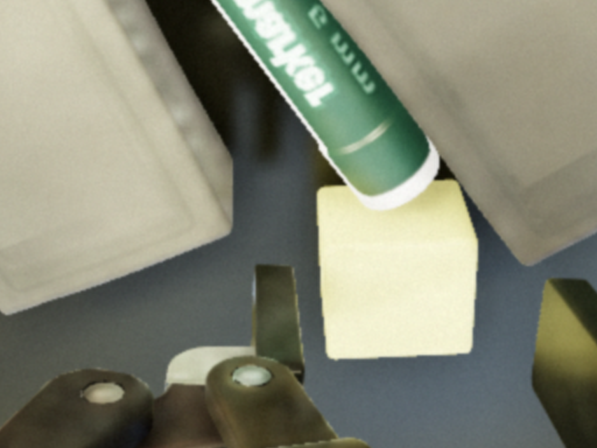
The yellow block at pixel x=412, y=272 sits 7.1 in from the camera.
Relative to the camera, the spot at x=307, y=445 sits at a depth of 4.1 in.
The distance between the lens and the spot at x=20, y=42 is 5.8 in.
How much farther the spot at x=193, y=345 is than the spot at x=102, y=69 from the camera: 2.6 in.
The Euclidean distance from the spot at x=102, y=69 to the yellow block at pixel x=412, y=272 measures 2.7 in.
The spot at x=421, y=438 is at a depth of 9.3 in.
